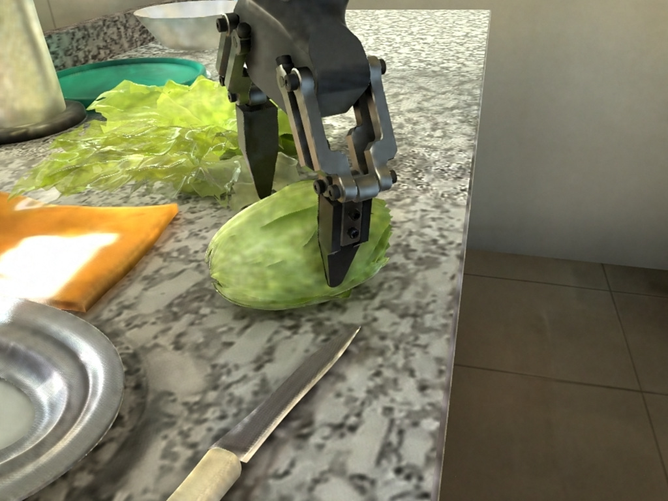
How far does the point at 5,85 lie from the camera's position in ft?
1.840

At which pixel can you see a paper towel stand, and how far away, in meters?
[68,120], 0.602 meters

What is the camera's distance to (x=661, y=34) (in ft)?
4.981

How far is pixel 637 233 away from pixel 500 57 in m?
0.745

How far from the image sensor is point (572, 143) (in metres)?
1.727

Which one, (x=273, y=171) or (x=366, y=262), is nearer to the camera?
(x=366, y=262)

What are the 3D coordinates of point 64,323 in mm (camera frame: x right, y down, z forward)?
(-139, 38, 285)

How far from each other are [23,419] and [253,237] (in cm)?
13.4

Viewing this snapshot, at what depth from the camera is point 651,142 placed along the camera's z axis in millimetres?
1667

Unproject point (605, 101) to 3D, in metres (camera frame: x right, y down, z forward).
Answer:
(0.807, -0.442, 1.640)

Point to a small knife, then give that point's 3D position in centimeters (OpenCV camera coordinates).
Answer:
(221, 453), at (-4.4, 7.9, 21.5)

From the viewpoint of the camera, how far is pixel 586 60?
1598mm

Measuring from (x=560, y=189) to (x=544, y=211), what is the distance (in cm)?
9.0

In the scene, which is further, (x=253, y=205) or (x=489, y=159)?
(x=489, y=159)

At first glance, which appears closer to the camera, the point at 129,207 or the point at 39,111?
the point at 129,207

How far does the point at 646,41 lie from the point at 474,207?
0.692 meters

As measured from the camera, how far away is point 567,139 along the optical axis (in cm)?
172.3

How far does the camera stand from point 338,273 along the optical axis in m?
0.275

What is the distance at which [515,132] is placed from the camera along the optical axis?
1751 millimetres
